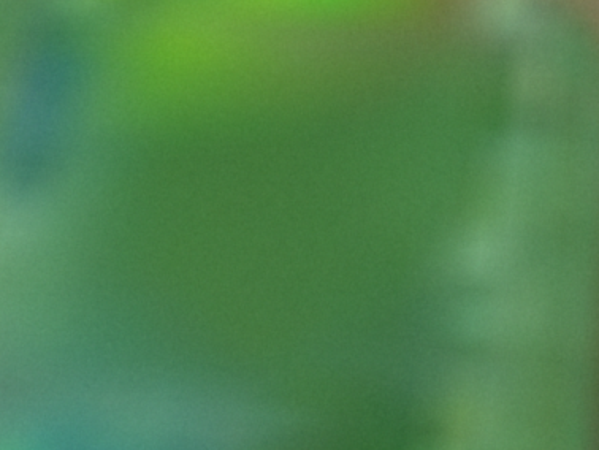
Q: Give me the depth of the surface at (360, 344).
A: 351mm.
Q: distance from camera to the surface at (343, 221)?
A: 368mm.
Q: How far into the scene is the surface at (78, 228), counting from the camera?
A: 374mm.
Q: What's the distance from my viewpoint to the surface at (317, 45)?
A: 395mm.
